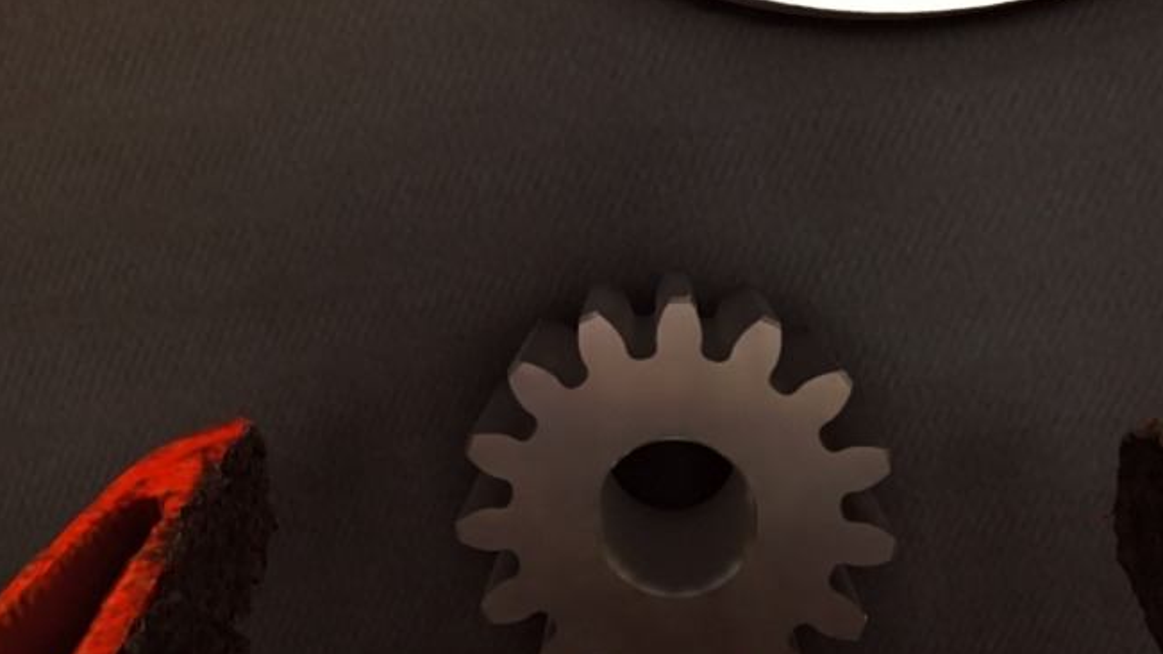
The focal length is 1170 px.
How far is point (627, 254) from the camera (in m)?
0.135
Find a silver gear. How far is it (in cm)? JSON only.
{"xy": [640, 386], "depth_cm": 11.1}
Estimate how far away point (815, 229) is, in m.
0.134
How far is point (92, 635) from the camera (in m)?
0.071
